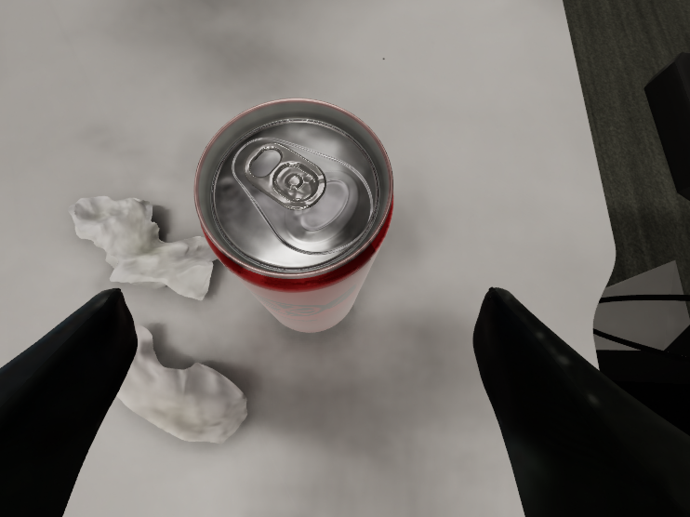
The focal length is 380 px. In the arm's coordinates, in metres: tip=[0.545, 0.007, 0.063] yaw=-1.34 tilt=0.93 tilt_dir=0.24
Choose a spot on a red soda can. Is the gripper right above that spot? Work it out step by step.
Red soda can: at (308, 211)
Spot straight below the gripper: (314, 339)
Gap right in the picture ≈ 0.002 m
Gap up in the picture ≈ 0.024 m
Picture right, in the arm's axes = (cos(yaw), sin(yaw)) = (cos(-1.34), sin(-1.34)) = (0.229, -0.973)
Picture up, in the arm's axes = (-sin(yaw), cos(yaw)) = (0.973, 0.229)
Move = gap right × picture right + gap up × picture up = 0.002 × (0.229, -0.973) + 0.024 × (0.973, 0.229) = (0.024, 0.004) m
Target = tip + move = (0.545, 0.007) + (0.024, 0.004) = (0.569, 0.011) m
Distance to move = √(0.024² + 0.004²) = 0.024 m
Lined up (within 0.02 m)? 0.024 ≥ 0.02, so no
